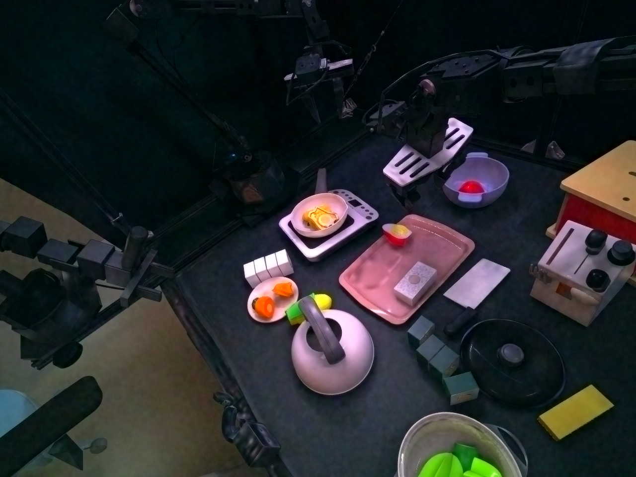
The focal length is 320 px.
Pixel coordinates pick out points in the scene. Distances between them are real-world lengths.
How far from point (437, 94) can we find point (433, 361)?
1.093 feet

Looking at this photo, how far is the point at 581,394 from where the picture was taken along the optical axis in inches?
14.87

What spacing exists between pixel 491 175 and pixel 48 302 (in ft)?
3.013

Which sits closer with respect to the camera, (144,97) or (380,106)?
(380,106)

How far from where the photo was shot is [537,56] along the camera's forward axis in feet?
0.849

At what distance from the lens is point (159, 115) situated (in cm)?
77.4

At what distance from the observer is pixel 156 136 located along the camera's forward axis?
2.537 ft

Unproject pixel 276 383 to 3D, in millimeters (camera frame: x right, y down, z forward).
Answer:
(-64, 225, 497)

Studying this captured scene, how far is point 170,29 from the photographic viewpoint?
76.8cm

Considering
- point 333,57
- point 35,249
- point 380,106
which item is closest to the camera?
point 380,106

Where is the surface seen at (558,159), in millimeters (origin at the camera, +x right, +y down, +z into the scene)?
(478, -158, 639)

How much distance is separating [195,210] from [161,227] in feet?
0.317

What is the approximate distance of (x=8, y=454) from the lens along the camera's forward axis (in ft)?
2.028

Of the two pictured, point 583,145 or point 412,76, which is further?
point 412,76

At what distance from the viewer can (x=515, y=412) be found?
393 mm

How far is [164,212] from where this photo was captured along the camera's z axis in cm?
85.3

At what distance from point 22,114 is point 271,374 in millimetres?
651

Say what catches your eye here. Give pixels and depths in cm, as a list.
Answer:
- black pot lid (506, 378): 40.9 cm
- toy kettle (332, 352): 40.5 cm
- halved toy food (392, 233): 59.8 cm
- white segmented block (283, 255): 63.2 cm
- grey-white block (423, 274): 53.4 cm
